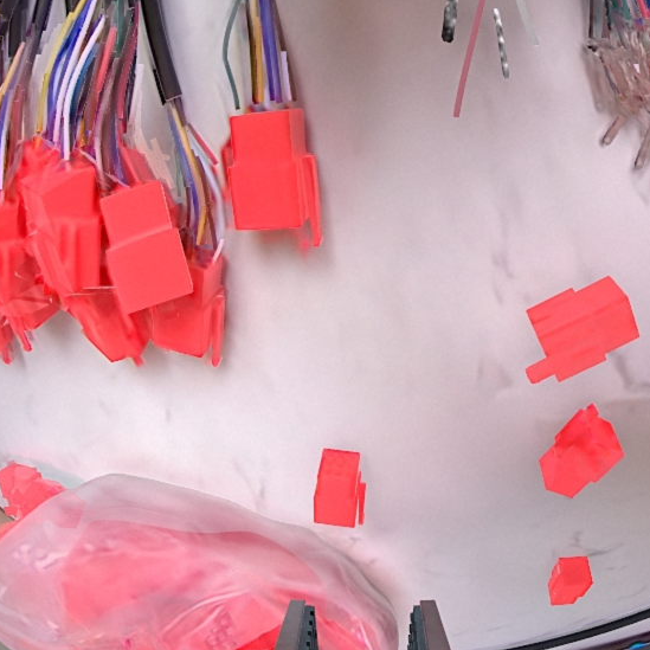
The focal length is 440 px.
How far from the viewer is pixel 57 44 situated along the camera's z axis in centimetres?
8.3

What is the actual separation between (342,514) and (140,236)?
0.123 meters

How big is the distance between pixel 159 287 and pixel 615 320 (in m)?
0.118

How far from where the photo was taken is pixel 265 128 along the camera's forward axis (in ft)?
0.312

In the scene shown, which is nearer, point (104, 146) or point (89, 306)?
point (104, 146)

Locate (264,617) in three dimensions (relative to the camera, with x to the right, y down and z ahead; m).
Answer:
(-0.023, 0.099, 0.127)

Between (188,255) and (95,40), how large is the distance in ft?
0.213

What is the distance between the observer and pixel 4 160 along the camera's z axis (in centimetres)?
9.3

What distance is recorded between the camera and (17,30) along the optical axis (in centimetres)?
9.6

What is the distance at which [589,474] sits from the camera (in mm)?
129

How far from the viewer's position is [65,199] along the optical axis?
86 millimetres

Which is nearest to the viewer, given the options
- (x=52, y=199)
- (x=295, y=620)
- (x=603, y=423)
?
(x=52, y=199)

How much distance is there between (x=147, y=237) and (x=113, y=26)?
0.169 feet

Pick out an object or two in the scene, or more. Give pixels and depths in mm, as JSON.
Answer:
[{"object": "red plastic connector housing", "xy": [568, 330], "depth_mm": 106}]

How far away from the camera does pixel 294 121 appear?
0.321 ft

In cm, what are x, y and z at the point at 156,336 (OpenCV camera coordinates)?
(-5.1, 0.3, 12.9)

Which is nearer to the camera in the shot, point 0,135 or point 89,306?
point 0,135

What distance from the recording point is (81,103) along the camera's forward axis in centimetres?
8.2
